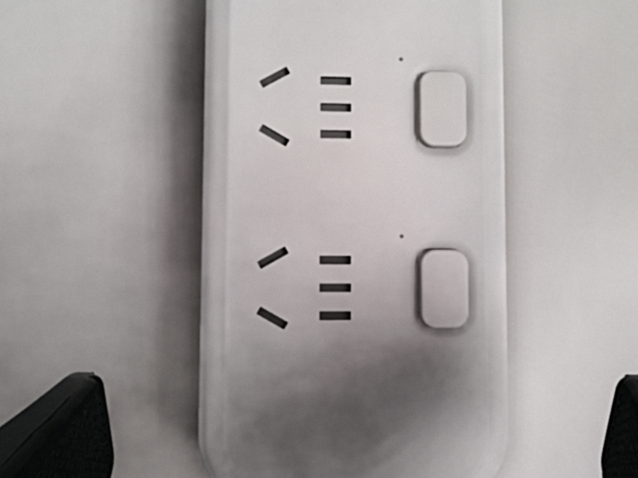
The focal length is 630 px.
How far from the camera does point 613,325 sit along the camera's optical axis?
0.175 metres

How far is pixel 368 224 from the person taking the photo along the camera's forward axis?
5.73 inches

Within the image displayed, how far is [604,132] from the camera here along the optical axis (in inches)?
6.98

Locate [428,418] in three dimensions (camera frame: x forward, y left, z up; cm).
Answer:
(14.4, -2.5, -4.1)

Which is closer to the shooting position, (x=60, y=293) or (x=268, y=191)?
(x=268, y=191)

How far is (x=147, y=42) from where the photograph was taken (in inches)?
6.77

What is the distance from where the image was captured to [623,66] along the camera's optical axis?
0.178 m

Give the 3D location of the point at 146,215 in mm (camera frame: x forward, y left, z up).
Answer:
(170, 46, 6)

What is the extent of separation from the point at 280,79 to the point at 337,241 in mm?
40

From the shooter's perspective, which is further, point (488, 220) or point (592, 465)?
point (592, 465)

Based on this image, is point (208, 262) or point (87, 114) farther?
point (87, 114)

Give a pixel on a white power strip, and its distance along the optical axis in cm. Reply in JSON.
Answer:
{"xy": [407, 346], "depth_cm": 14.5}

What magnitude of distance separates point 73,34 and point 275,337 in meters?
0.101

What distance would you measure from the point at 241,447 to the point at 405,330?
45mm

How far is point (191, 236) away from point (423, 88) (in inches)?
2.86

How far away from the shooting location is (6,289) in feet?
0.551

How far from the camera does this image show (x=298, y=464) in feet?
0.468

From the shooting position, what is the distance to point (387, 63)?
14.7 cm
